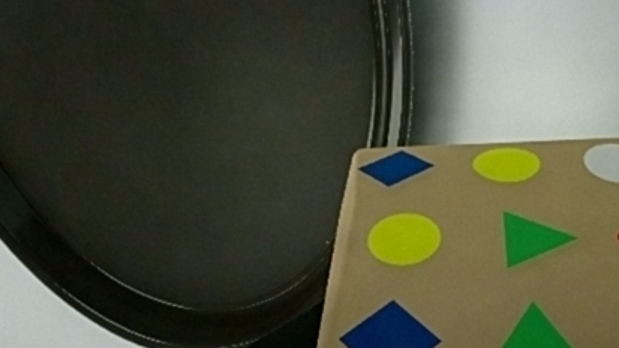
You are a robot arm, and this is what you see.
Distance, the tan puzzle cube at (561, 299) to point (541, 101) (cm)?
11 centimetres
Distance, point (132, 194) to point (312, 48) (cm)?
12 centimetres
Distance, point (618, 50) to point (579, 69) (cm)?
1 centimetre
